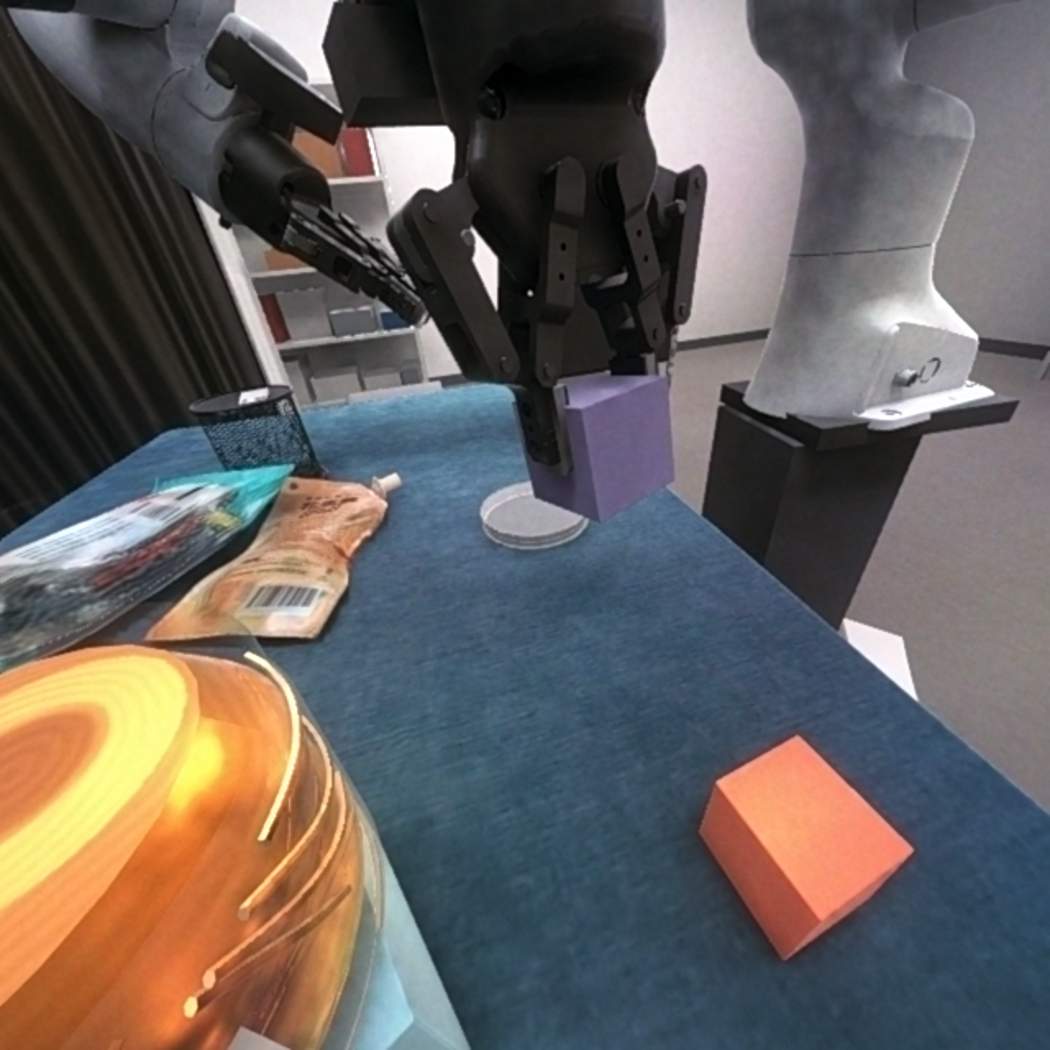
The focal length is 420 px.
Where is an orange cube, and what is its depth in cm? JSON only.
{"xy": [757, 819], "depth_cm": 12.2}
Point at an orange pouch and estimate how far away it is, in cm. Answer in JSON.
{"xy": [304, 594], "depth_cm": 26.4}
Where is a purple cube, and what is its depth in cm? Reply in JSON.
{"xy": [616, 460], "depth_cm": 17.8}
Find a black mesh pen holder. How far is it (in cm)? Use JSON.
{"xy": [260, 401], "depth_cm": 37.2}
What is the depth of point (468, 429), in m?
0.532
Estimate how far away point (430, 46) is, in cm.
13.0
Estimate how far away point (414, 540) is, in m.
0.326
